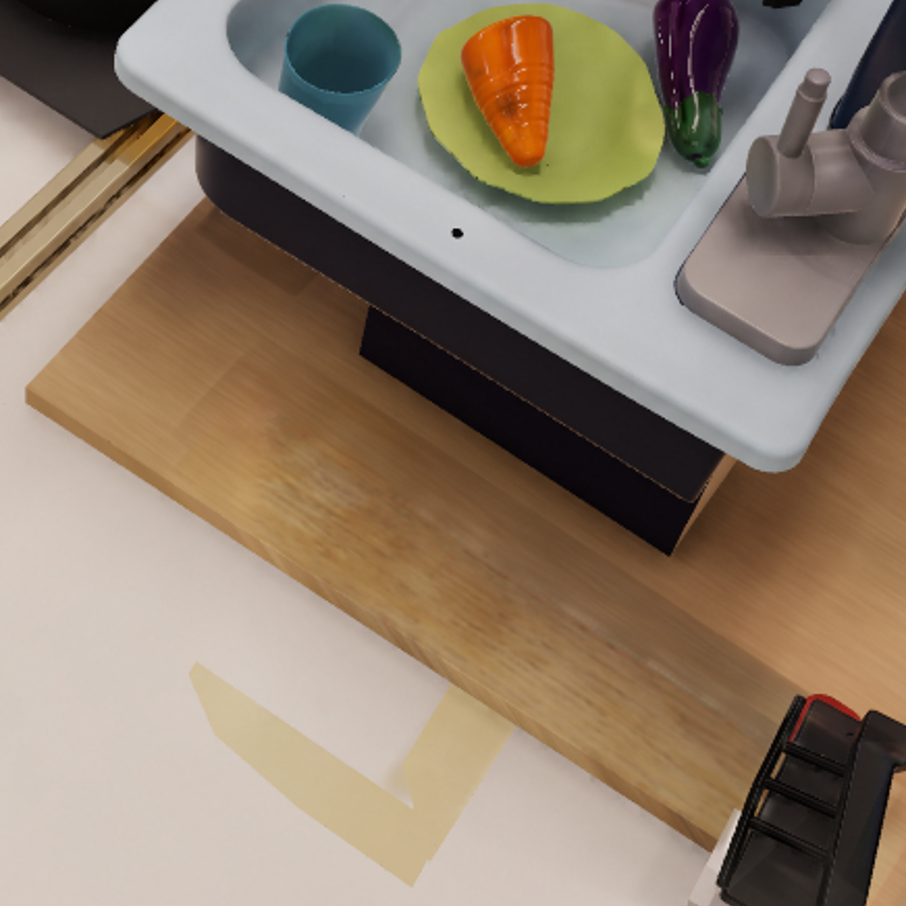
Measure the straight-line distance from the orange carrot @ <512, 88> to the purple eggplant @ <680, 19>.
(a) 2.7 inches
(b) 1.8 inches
(a)
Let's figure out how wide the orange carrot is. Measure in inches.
1.0 inches.
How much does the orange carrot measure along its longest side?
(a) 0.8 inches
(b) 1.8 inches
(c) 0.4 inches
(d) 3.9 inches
(b)
